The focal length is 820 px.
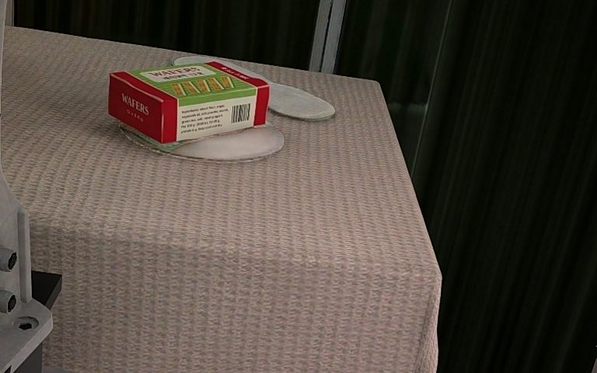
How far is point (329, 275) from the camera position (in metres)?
0.720

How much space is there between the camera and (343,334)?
29.22 inches

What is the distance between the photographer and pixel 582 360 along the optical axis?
141.6 cm

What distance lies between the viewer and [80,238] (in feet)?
2.315

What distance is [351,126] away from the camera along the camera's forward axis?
3.473ft

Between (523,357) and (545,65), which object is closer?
(545,65)

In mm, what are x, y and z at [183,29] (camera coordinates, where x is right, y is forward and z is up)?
(-209, 1503, 287)

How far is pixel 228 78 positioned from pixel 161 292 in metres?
0.317

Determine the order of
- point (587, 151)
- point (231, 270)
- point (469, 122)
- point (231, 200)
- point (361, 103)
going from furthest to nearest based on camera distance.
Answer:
point (469, 122), point (587, 151), point (361, 103), point (231, 200), point (231, 270)

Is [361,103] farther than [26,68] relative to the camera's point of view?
Yes

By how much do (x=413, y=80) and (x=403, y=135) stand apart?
0.105m

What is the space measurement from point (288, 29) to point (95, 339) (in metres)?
0.916

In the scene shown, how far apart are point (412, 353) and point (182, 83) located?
38.8cm

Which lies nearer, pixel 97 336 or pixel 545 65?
pixel 97 336

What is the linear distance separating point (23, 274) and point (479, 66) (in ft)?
3.328

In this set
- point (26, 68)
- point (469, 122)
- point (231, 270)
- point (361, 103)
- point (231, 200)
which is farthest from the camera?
point (469, 122)

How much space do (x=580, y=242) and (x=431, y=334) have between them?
72.1 centimetres

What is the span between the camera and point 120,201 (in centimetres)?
75.5

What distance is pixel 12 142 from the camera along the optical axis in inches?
33.12

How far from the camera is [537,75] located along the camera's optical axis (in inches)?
52.78

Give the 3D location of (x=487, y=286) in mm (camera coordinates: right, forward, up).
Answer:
(340, 1484, -180)

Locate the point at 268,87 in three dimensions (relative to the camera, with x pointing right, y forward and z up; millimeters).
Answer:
(-35, 953, 115)

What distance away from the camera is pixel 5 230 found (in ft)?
1.668
